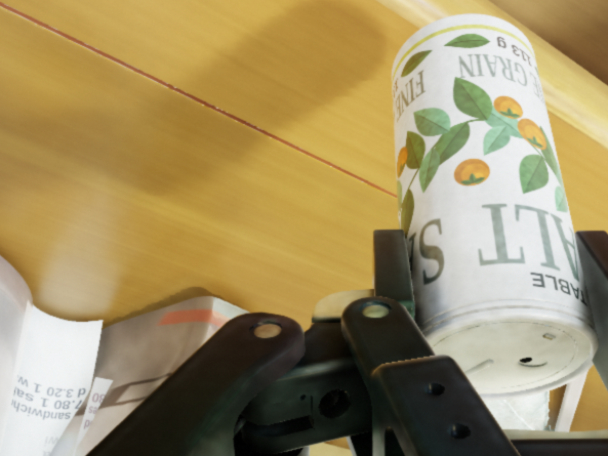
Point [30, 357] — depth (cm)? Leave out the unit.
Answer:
42.6
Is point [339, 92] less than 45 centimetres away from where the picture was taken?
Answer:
yes
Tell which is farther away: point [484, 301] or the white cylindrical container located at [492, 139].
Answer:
white cylindrical container located at [492, 139]
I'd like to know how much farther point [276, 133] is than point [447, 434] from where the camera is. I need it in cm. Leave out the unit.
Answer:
21.8
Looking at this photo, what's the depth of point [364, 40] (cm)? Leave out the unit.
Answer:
25.8
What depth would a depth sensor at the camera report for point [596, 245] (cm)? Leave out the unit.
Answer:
15.0
